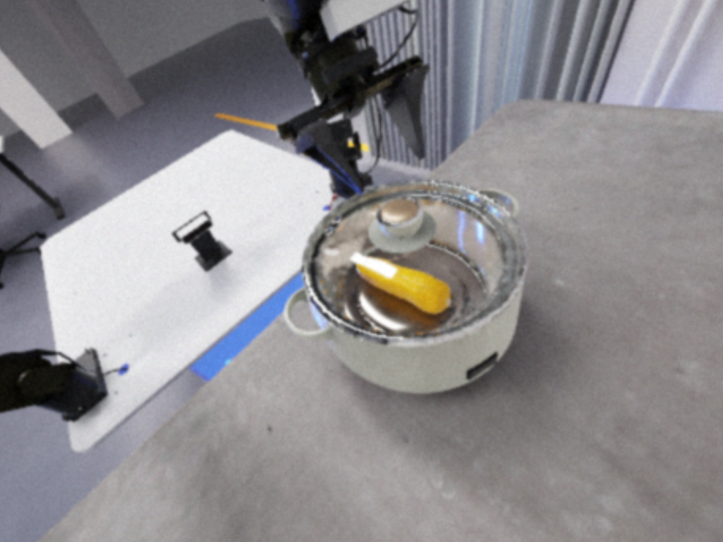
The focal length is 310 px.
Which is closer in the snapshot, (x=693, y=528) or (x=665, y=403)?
(x=693, y=528)

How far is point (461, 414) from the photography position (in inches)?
14.72

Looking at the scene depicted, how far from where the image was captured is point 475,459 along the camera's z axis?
34.8cm

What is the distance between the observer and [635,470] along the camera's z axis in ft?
1.091

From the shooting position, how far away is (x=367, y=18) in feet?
0.713

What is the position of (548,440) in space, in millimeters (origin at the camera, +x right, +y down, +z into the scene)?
(171, 162, 352)

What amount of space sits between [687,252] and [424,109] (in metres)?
1.420

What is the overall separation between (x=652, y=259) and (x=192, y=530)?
2.100ft

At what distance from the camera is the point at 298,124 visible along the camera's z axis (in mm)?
259

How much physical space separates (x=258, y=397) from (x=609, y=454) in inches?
14.74

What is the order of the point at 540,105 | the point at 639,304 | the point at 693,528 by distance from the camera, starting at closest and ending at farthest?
1. the point at 693,528
2. the point at 639,304
3. the point at 540,105

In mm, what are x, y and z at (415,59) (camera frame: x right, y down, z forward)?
(47, -222, 314)

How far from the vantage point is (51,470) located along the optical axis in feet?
3.634

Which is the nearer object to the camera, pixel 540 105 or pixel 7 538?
pixel 540 105

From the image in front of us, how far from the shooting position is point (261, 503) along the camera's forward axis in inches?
13.38

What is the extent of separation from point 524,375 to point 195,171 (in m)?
0.921

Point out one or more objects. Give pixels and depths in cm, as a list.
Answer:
- clear glass lid (359, 261): 32.3 cm
- pale green pot (382, 370): 33.2 cm

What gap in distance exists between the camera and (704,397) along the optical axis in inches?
14.25
